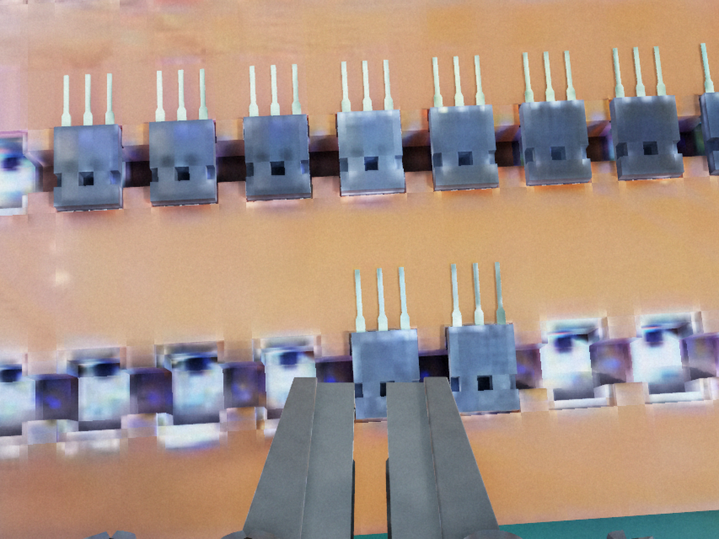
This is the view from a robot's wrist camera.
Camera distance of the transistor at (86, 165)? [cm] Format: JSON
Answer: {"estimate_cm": 24.9}
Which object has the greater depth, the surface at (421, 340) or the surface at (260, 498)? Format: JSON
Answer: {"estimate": "surface at (421, 340)"}
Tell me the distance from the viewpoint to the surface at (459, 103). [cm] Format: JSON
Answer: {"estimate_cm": 25.6}
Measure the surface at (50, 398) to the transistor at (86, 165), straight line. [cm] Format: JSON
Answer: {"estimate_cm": 5.9}
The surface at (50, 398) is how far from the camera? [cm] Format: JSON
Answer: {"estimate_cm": 25.3}
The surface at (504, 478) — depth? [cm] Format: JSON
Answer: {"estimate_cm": 23.9}
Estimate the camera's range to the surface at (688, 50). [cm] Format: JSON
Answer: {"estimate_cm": 26.2}
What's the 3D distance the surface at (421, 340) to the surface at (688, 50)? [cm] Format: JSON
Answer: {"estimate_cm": 10.4}
